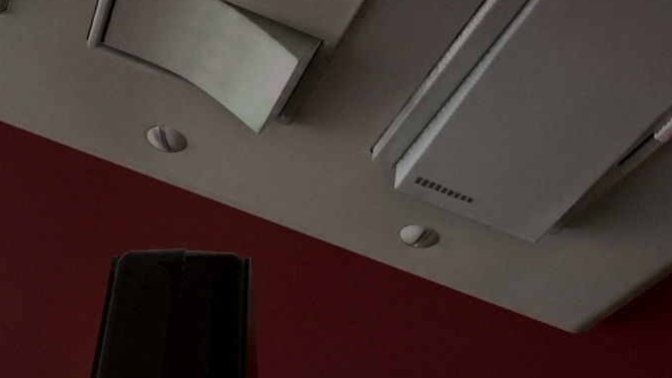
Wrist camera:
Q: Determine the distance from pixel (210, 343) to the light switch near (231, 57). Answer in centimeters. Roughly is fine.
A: 6 centimeters
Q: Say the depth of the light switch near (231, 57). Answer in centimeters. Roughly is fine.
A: 14 centimeters
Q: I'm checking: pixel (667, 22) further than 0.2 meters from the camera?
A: no
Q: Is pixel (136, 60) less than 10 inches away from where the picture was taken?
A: yes
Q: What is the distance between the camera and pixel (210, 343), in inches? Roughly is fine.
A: 4 inches
